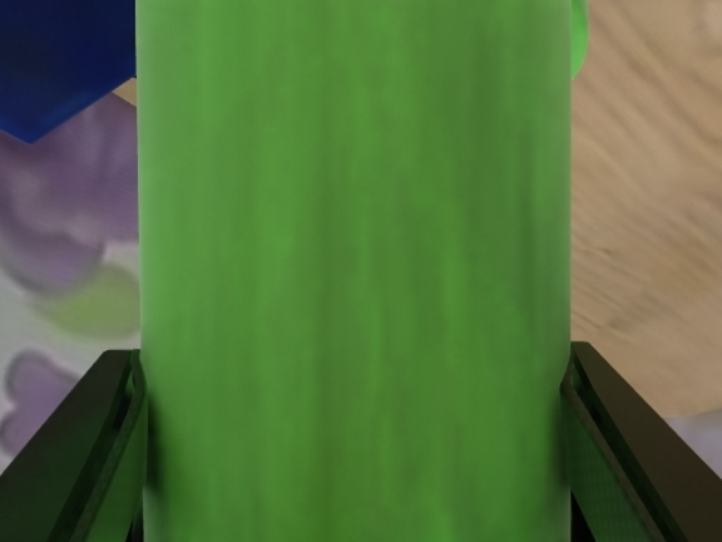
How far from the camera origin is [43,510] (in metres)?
0.081

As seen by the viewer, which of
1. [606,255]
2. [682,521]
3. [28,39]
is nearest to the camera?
[682,521]

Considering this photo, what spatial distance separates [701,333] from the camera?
18.73 inches

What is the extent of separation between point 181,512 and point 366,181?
0.118 feet

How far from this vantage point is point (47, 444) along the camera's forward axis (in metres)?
0.091

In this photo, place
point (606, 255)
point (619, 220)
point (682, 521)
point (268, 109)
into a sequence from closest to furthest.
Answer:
point (682, 521) → point (268, 109) → point (619, 220) → point (606, 255)

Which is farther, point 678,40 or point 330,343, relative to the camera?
point 678,40

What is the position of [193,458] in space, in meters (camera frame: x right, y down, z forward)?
(-0.016, 0.017, 0.092)

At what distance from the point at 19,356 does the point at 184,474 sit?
0.630ft

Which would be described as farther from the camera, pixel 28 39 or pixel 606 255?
pixel 606 255

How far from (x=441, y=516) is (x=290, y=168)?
0.119 ft

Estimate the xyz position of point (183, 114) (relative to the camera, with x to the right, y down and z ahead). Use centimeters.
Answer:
(-1.9, -1.7, 10.8)

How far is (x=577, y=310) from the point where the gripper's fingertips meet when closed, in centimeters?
35.0

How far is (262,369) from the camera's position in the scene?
9.1cm

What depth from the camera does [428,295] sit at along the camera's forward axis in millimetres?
93

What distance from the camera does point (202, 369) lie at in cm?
9.5

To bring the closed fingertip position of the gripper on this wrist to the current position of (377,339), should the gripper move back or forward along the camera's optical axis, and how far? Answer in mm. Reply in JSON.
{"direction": "back", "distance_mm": 25}

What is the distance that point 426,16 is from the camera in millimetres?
106

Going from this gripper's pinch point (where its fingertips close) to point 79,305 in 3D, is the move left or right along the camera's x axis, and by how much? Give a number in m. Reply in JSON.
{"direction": "left", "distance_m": 0.081}

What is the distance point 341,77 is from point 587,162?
0.260 m

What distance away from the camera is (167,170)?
0.355 feet

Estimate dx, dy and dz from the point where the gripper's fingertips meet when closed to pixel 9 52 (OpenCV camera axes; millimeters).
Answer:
(-81, -66, 112)

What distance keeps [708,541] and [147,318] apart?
0.196ft

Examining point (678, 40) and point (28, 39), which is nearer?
point (28, 39)

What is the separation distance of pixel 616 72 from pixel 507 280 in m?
0.224

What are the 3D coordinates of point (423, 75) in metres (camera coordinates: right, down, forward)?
(0.006, -0.020, 0.103)

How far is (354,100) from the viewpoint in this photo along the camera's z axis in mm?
100
